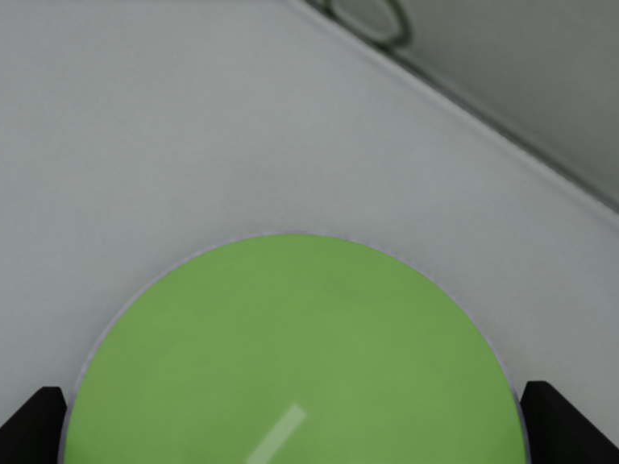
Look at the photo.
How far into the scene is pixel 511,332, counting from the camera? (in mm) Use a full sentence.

Relative to the camera, pixel 511,332 sits at a depth of 187 millimetres.

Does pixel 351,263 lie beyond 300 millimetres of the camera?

no

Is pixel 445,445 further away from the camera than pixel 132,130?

no

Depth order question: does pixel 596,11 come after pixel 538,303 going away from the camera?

no

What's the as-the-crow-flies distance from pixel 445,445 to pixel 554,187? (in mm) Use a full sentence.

Pixel 445,445 and pixel 554,187 sit about 134 millimetres from each other.

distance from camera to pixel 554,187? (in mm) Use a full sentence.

Pixel 554,187 has a depth from the camera of 206 millimetres.

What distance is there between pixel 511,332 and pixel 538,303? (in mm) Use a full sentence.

The segment joining pixel 511,332 and pixel 538,303 has a length of 12 millimetres.

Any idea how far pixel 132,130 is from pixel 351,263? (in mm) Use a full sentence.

The distance of pixel 132,130 from pixel 351,263 is about 129 millimetres.

